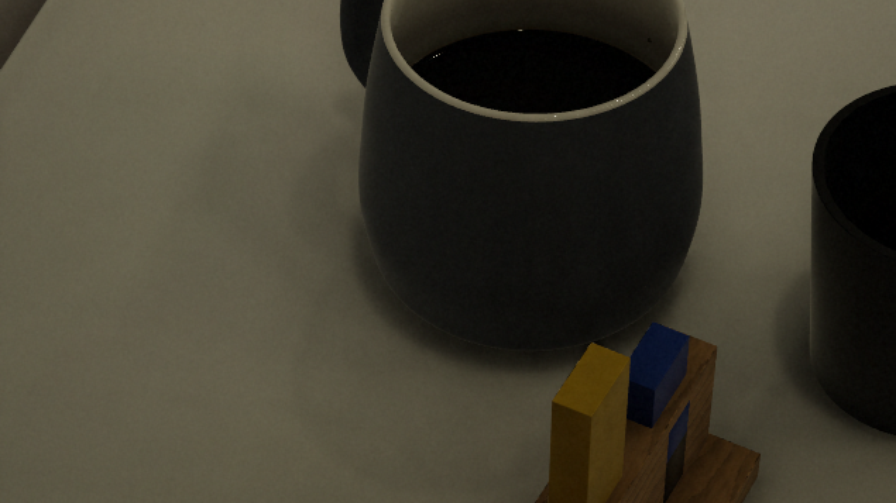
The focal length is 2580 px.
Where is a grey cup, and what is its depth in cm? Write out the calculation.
Location: (558, 89)
Edge pixels: (359, 153), (701, 116)
Span in the image = √((701 - 359)² + (153 - 116)²) = 344 px
Physical span ≈ 9.0 cm
Distance from the camera = focal length · physical span / span in the image = 2580 · 9.0 / 344 = 67.5 cm
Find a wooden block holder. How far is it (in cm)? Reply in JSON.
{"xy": [659, 475], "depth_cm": 63.0}
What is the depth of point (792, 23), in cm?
79.9
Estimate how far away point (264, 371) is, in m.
0.692
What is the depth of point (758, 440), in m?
0.678
